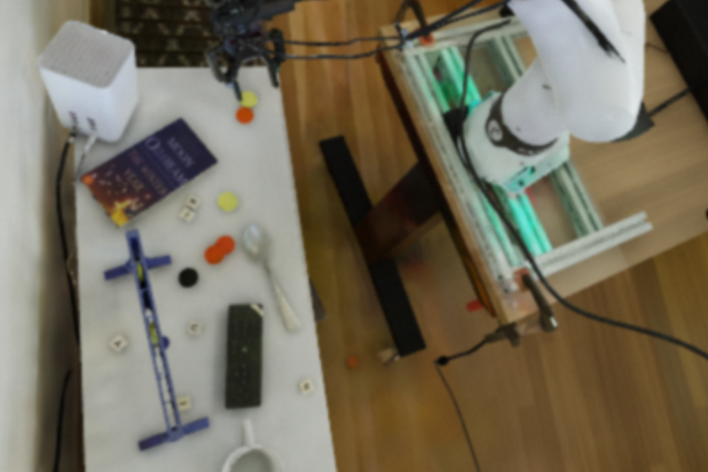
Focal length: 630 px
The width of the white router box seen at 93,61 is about 13.3 cm.
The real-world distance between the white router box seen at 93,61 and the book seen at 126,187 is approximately 22.4 cm.
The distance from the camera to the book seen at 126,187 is 103.1 cm.
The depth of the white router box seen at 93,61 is 90.9 cm.
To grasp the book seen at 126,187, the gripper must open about 10.8 cm.
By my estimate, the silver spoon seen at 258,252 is 109.2 cm from the camera.
